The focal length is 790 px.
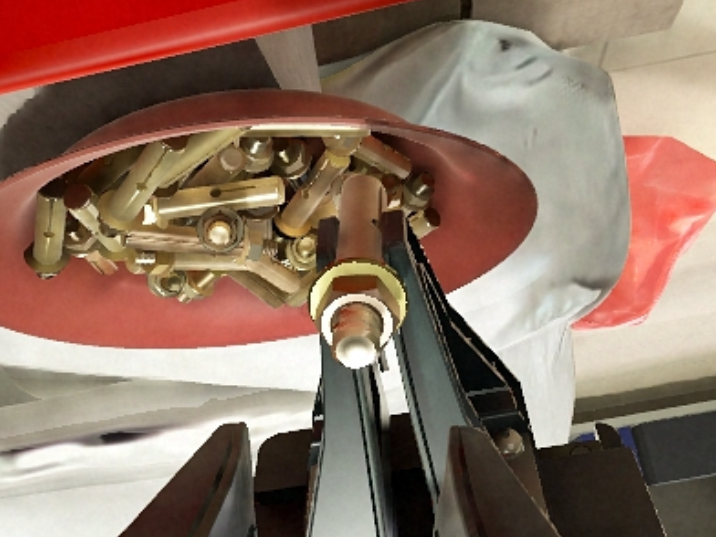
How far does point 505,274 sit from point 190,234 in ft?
0.72

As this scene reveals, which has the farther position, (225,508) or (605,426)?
(605,426)

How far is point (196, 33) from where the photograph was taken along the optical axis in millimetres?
175

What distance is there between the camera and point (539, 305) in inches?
17.84

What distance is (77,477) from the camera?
461 mm

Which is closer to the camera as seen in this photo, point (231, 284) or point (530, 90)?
point (231, 284)

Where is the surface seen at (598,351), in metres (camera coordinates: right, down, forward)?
(0.548, 0.190, 1.793)

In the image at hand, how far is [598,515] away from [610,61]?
0.53 m

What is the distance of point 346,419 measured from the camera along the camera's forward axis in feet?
0.48

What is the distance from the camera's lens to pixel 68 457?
1.486 ft

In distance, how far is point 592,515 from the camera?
0.18m

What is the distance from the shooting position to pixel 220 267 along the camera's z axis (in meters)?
0.34

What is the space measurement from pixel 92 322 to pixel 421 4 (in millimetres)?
227

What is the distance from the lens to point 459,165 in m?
0.28

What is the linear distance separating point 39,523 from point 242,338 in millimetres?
167

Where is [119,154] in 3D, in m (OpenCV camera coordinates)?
(-0.081, -0.039, 0.270)

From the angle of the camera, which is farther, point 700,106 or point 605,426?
point 700,106
